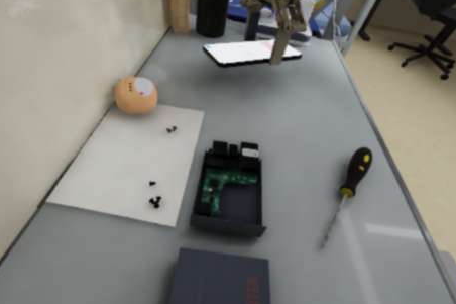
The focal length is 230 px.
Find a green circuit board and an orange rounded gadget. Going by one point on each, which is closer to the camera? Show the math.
Green circuit board: at (243, 163), depth ≈ 26.9 cm
Orange rounded gadget: at (142, 90), depth ≈ 30.7 cm
Compare the depths: 26.9 < 30.7
Closer: green circuit board
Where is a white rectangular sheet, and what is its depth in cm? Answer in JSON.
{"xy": [106, 184], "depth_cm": 24.1}
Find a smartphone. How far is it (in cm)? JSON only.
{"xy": [243, 54], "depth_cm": 38.0}
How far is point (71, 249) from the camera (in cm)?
19.8
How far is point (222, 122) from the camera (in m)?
0.33
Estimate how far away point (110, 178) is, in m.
0.25
